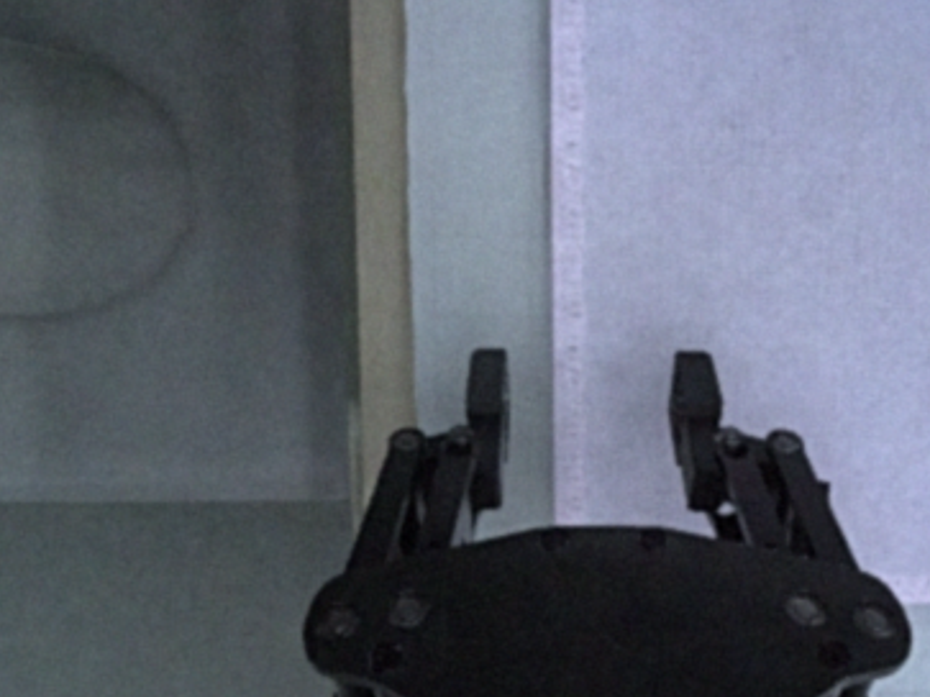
In image terms, is the surface at (x=749, y=139) left of the end effector? (Y/N)
N
how much further does the gripper need to advance to be level with the surface at (x=749, y=139)
~49 mm
